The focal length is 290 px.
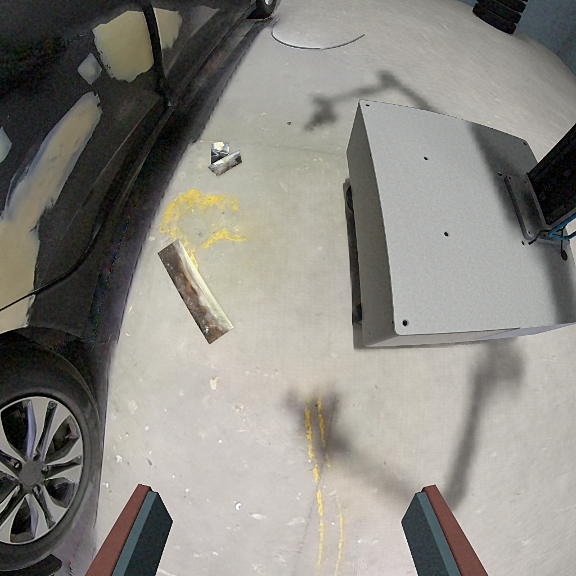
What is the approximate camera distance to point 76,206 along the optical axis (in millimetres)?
513

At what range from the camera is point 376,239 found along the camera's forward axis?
0.515 metres

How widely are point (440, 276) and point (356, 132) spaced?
418 mm

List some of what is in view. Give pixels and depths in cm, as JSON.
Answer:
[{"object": "long rusty brown strip", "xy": [176, 262], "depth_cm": 87.5}, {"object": "black car wheel", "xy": [61, 384], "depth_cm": 53.0}, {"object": "grey quadrilateral sheet", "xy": [230, 158], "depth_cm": 99.5}]

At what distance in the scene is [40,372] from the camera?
0.458 metres

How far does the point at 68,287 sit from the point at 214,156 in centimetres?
72.2

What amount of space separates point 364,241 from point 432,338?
0.254 metres

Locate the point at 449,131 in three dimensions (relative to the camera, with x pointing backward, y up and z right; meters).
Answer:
(-0.555, 0.387, 0.399)

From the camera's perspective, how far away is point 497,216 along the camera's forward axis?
48.7cm

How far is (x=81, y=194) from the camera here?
0.518 meters

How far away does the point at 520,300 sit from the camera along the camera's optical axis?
434 millimetres

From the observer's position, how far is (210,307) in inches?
32.84

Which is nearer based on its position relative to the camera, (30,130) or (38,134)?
(30,130)

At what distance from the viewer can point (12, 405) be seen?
1.338 feet

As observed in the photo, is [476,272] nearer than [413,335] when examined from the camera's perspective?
No

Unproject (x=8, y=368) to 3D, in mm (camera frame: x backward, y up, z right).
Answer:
(-364, -163, -566)

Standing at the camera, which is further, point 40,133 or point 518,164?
point 518,164

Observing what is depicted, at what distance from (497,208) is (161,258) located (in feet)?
3.166
